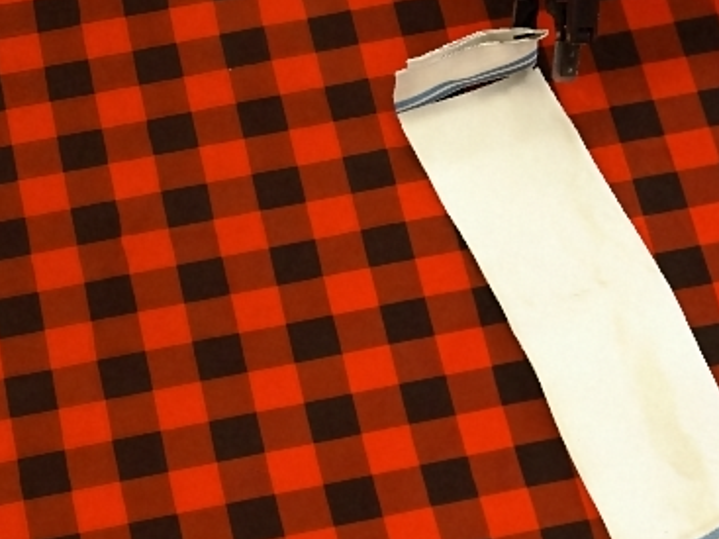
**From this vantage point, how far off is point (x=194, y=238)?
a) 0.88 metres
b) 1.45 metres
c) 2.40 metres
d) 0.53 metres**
c

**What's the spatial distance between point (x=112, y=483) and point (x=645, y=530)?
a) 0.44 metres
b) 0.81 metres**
a

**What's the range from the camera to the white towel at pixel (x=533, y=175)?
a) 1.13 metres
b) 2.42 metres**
b

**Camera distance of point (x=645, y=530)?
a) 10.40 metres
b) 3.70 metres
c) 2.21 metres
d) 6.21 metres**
c

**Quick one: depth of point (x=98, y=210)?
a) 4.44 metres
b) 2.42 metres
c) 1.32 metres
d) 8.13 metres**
b

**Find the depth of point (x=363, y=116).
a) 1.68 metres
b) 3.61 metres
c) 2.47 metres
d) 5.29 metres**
c

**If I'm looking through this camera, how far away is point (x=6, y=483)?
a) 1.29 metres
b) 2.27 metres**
b

